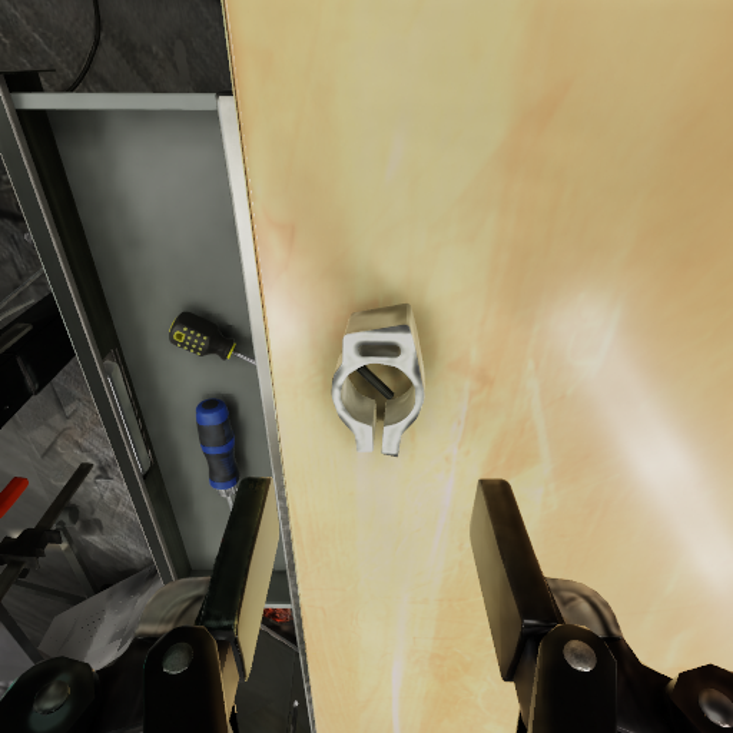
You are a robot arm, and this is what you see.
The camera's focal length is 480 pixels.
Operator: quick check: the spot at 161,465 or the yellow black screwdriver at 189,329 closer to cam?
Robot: The yellow black screwdriver at 189,329.
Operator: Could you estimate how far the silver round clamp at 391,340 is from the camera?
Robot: 5.9 in.
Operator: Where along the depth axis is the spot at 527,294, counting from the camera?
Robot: 6.3 in.
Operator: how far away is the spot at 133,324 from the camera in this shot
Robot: 19.1 in.
